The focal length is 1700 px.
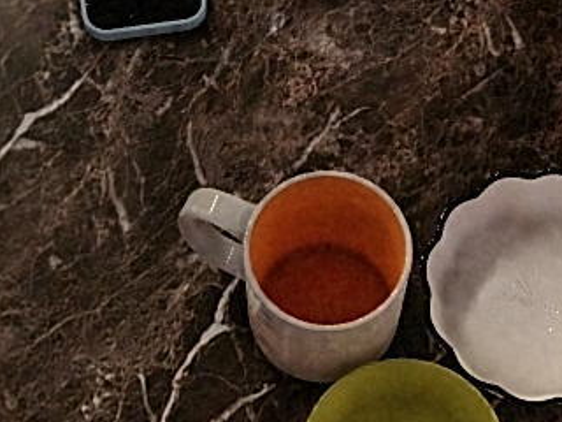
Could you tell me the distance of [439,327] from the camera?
97.4 cm

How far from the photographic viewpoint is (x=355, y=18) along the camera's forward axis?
41.85 inches

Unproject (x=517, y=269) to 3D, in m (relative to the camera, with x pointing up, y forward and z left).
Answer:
(-0.035, 1.001, -0.139)

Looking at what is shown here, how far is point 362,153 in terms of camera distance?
3.388 ft

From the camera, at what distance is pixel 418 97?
41.13 inches

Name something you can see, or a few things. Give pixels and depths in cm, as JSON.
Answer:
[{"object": "light blue phone case", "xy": [174, 25], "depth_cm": 104.9}, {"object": "white scalloped bowl", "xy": [554, 308], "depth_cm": 99.3}]

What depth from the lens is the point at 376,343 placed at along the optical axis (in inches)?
36.74

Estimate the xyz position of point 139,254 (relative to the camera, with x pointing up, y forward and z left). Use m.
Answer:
(-0.025, 1.012, 0.083)

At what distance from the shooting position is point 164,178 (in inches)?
40.47

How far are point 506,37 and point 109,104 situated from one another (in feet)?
0.817

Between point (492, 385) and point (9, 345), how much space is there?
0.278 meters

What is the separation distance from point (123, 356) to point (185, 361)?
3.5 centimetres

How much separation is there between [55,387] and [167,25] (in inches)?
9.06

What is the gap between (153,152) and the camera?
1.034 meters

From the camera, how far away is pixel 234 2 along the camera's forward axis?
42.00 inches
